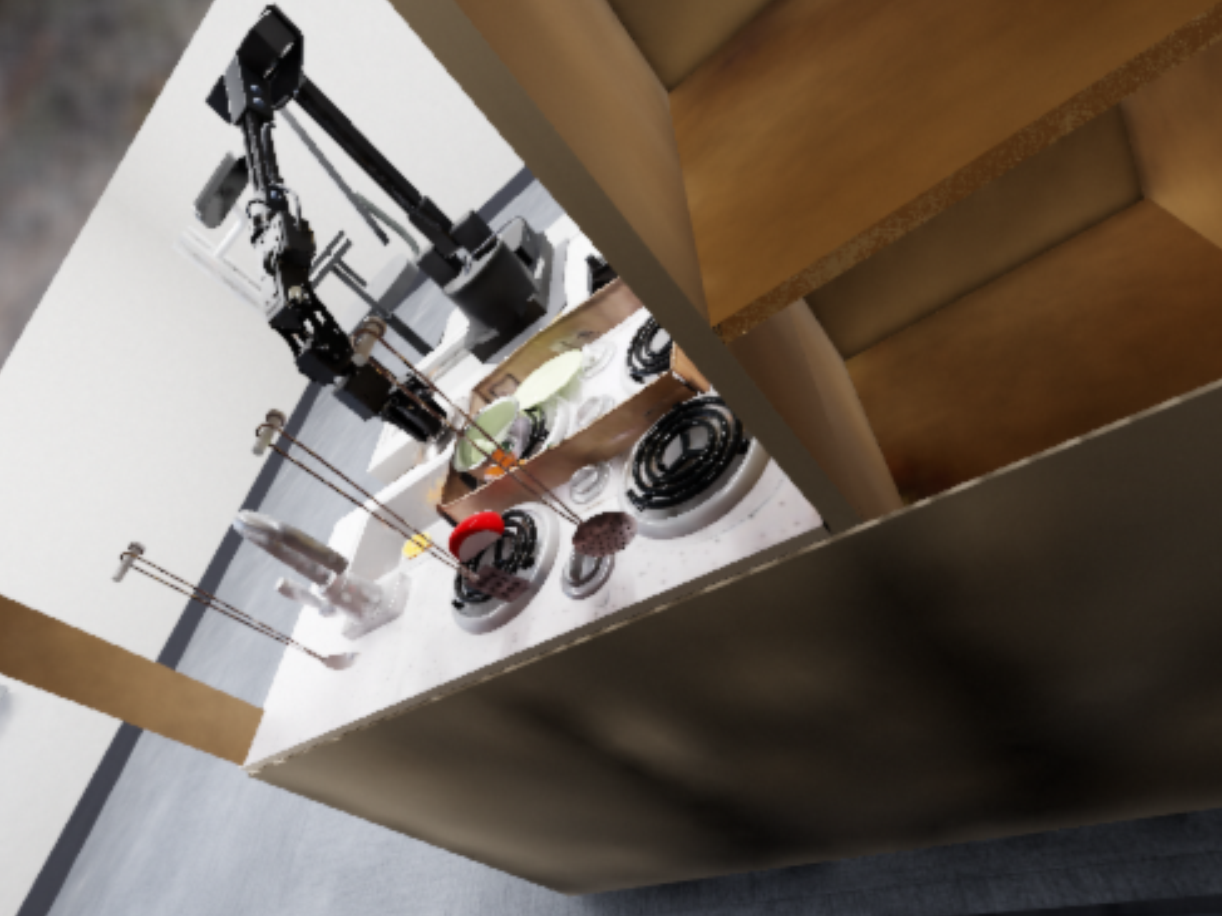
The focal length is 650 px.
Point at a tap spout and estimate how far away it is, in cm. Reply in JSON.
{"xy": [252, 528], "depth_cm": 55.6}
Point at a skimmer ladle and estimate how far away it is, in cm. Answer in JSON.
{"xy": [623, 530], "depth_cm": 40.7}
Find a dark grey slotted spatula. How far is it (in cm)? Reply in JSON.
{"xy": [508, 585], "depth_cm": 47.0}
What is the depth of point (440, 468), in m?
0.817
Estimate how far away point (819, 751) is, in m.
0.570
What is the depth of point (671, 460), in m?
0.489
